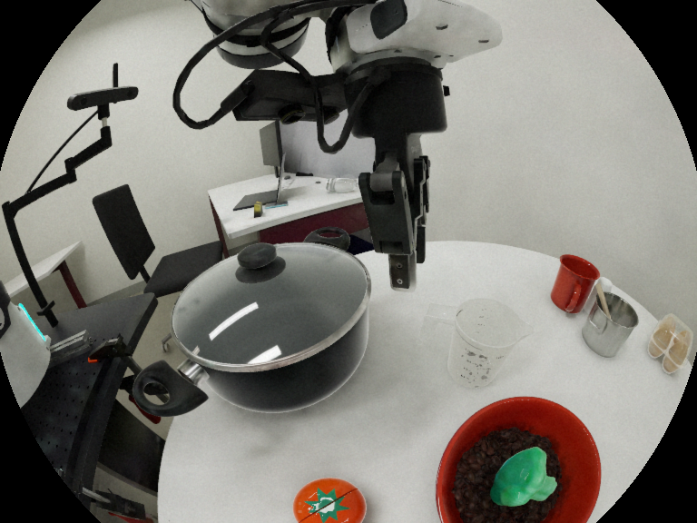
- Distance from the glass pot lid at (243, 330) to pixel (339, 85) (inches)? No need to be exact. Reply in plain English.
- Approximately 8 inches.
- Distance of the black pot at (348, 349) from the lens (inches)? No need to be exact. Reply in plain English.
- Close to 9 inches.
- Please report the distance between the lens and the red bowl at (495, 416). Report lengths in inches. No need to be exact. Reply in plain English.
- I'd say 7 inches.
